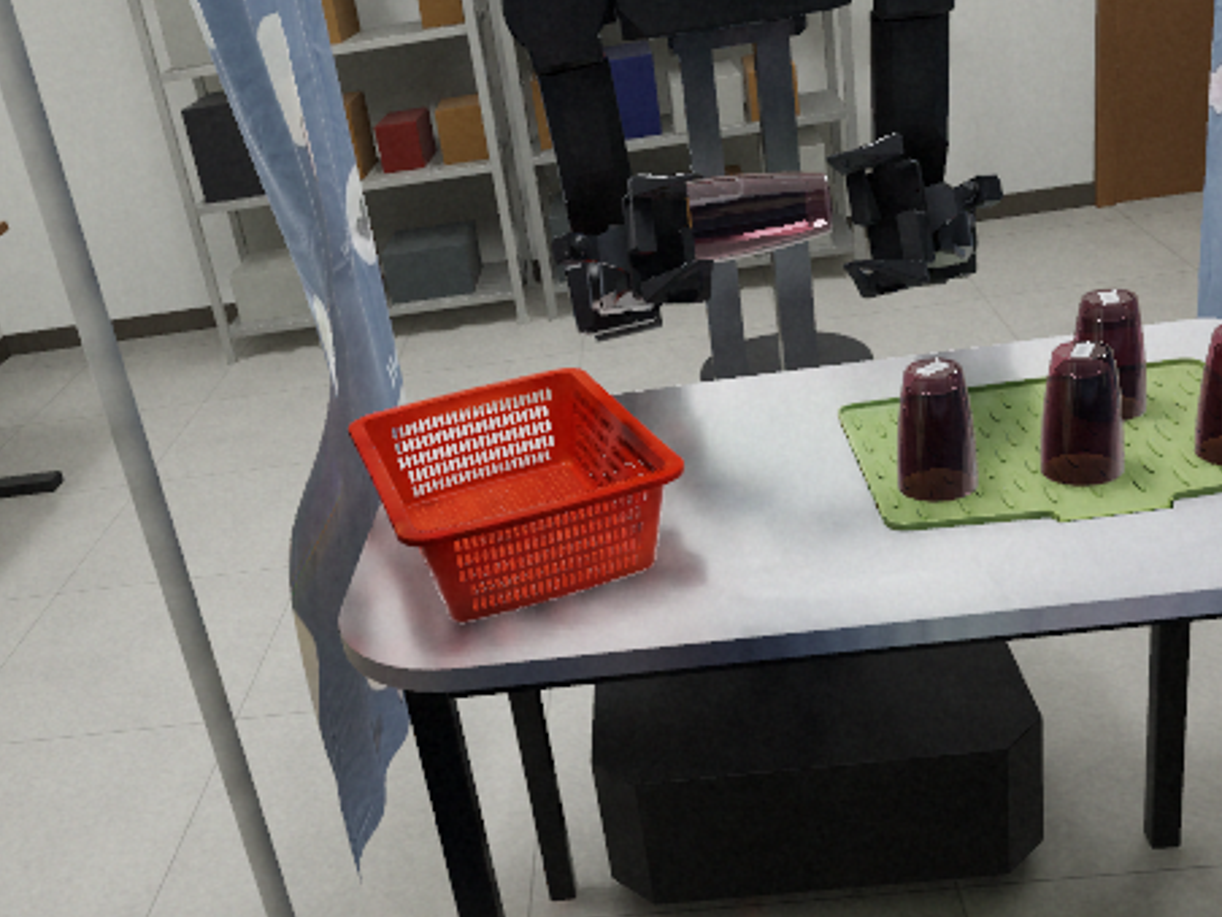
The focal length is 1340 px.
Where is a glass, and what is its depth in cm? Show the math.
Pixel: (793, 204)
Edge pixels: (692, 222), (832, 204)
Apparent size = √((832 - 692)² + (222 - 204)²) = 141 px
Physical size ≈ 12.3 cm
Distance = focal length · physical size / apparent size = 1340 · 12.3 / 141 = 116.9 cm
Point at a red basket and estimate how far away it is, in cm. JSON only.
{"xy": [593, 485], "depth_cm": 143.1}
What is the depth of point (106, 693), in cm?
268.0
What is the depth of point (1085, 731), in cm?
210.1
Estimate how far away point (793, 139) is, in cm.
167.1
